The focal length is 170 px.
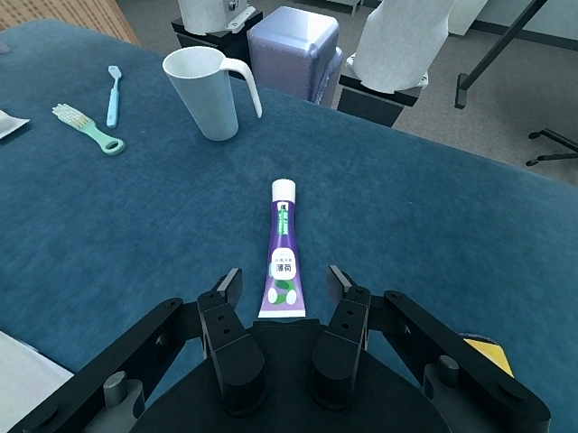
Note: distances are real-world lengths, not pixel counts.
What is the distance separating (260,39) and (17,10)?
99.5 cm

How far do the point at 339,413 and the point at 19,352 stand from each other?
325mm

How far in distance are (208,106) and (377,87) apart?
34.4 centimetres

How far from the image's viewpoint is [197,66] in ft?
0.837

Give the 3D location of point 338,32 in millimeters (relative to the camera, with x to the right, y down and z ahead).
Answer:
(141, -530, 481)

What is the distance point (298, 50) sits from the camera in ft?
1.372

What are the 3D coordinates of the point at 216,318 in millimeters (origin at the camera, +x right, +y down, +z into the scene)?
(-31, 43, 71)

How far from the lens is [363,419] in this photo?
4.3 centimetres

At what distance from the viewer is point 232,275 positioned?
125 mm

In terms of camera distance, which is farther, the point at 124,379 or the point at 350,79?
the point at 350,79

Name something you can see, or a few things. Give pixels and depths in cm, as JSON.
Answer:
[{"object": "light blue cup", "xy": [204, 70], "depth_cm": 26.2}, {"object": "purple toothpaste tube", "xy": [282, 272], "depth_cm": 19.1}, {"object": "toothbrush", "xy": [117, 73], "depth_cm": 36.4}, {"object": "green brush", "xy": [84, 126], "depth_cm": 29.9}]

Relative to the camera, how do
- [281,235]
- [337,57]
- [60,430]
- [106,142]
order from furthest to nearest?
[337,57] → [106,142] → [281,235] → [60,430]

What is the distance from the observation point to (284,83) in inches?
19.49

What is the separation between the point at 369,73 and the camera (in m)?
0.349

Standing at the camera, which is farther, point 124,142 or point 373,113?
point 373,113

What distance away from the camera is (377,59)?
328mm

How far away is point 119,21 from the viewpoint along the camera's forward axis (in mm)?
863
